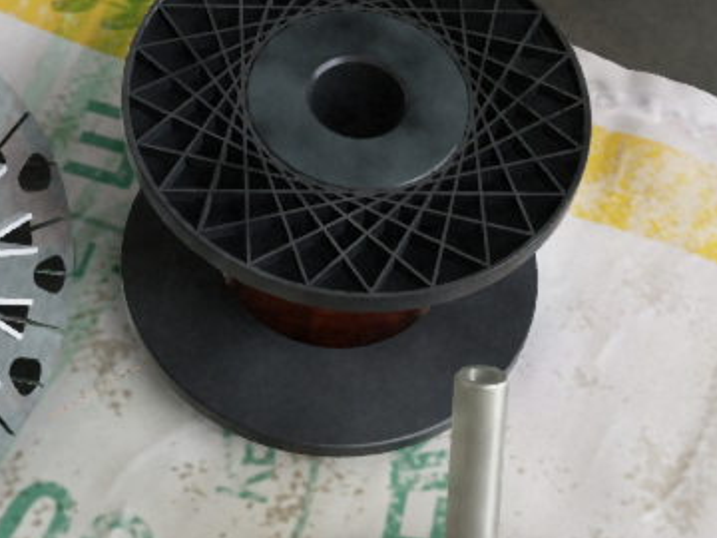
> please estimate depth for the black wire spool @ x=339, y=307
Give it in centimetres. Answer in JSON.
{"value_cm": 47.9}
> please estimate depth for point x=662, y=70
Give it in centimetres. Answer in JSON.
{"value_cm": 87.2}
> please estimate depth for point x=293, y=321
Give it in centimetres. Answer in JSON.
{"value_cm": 54.3}
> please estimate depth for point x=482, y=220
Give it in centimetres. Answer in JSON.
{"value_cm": 49.2}
